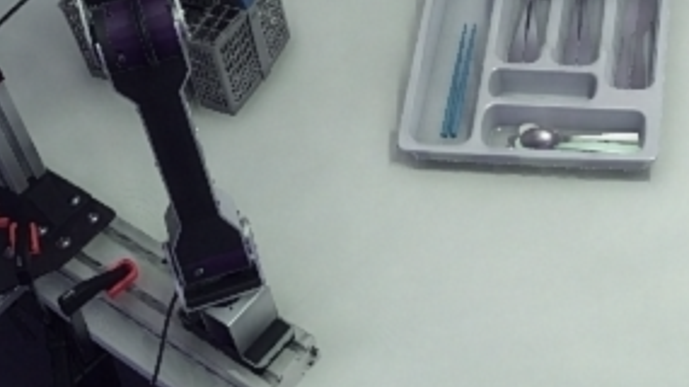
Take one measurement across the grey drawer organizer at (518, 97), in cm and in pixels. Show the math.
Actual size ≈ 28.7 cm
Edges: (418, 34), (666, 50)
Size in the image = √((666 - 418)² + (50 - 34)²) = 249 px
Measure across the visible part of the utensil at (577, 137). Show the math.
Actual size ≈ 13.2 cm
Edges: (519, 137), (638, 137)
Size in the image = 638 - 519 = 119 px
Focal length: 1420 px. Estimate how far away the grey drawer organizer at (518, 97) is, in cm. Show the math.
Depth = focal length × actual size / size in the image = 1420 × 28.7 / 249 = 163.7 cm
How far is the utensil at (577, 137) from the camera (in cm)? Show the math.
Depth = focal length × actual size / size in the image = 1420 × 13.2 / 119 = 157.5 cm
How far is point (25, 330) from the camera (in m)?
1.716
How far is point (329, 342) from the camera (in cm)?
144.5
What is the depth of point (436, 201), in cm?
155.5
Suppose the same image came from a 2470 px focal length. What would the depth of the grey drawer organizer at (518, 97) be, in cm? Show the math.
Depth = focal length × actual size / size in the image = 2470 × 28.7 / 249 = 284.7 cm
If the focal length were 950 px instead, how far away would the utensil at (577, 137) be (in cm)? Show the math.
Depth = focal length × actual size / size in the image = 950 × 13.2 / 119 = 105.4 cm
